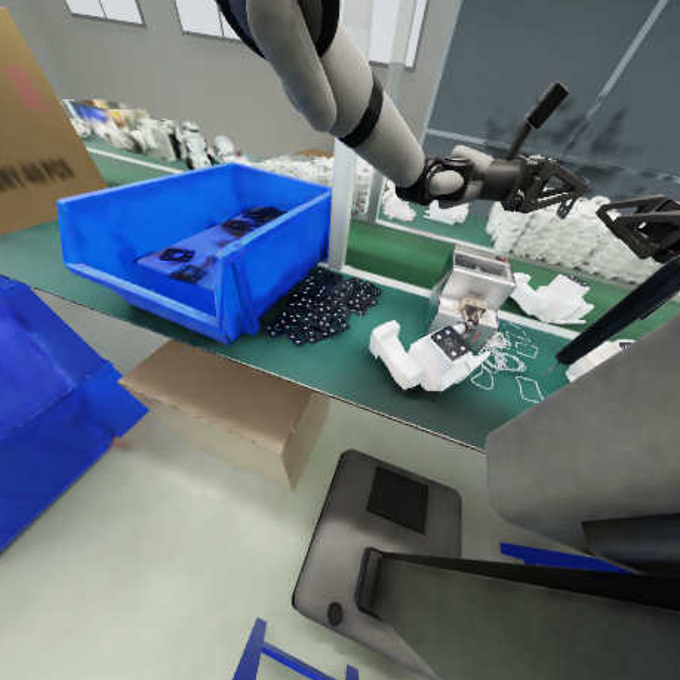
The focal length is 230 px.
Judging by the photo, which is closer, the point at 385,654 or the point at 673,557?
the point at 673,557

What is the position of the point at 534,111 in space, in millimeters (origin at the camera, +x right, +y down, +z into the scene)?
(275, -315, 337)

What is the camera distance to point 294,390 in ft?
2.158

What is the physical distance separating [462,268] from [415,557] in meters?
0.576

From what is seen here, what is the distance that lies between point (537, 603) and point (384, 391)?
0.959 feet

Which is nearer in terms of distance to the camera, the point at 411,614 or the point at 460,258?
the point at 411,614

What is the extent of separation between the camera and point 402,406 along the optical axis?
40.1cm

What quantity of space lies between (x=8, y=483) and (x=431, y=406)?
50.05 inches

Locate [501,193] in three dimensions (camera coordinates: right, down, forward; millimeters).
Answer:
(275, -241, 394)

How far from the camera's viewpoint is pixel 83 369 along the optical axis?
811mm

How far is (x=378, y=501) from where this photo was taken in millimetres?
737

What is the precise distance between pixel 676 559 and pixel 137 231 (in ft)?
2.606

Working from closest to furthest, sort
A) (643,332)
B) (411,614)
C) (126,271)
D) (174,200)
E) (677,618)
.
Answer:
(677,618) → (411,614) → (126,271) → (174,200) → (643,332)

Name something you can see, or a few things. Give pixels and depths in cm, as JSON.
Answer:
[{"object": "black cylinder", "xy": [603, 331], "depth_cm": 35.0}, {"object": "large blue bin", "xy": [95, 222], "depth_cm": 44.9}]

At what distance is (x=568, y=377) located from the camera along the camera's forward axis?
0.475 metres

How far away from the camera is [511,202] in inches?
14.81

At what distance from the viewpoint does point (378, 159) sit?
314 millimetres

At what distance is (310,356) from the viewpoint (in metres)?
0.466
